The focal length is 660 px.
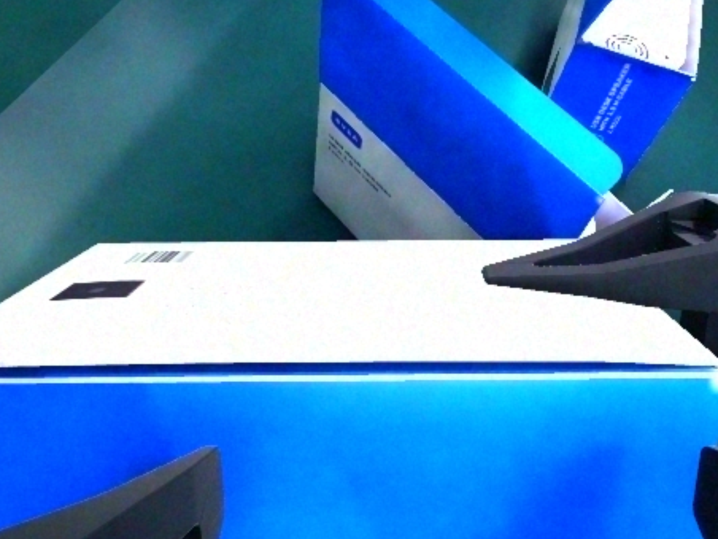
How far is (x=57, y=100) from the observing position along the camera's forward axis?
1.637ft

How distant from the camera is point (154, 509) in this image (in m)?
0.089

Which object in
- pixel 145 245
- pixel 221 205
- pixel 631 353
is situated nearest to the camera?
pixel 631 353

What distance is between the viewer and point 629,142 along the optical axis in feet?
1.581

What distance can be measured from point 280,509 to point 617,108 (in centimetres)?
40.8

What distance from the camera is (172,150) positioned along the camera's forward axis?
48.6 centimetres

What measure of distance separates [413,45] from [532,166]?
0.261ft

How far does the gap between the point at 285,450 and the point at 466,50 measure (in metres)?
0.207

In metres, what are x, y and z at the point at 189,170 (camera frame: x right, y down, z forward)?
(-0.121, -0.071, 0.478)

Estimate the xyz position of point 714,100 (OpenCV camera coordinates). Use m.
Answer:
(0.319, -0.151, 0.577)

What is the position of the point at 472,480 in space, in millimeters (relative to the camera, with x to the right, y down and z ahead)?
(25, 47, 147)

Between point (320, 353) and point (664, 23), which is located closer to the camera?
point (320, 353)

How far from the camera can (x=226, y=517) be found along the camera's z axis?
152 millimetres

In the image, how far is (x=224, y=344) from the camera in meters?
0.150

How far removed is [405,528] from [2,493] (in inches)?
3.56

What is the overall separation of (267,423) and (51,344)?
2.10 inches

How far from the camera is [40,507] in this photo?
0.152 m

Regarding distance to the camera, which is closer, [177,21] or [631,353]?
[631,353]

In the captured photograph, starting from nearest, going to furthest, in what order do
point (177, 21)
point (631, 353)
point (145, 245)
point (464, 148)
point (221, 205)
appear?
point (631, 353) < point (145, 245) < point (464, 148) < point (221, 205) < point (177, 21)

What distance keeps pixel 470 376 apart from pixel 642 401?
38 mm

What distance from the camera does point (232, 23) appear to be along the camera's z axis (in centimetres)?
56.4

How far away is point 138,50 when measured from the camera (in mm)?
535

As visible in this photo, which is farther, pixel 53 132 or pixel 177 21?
pixel 177 21
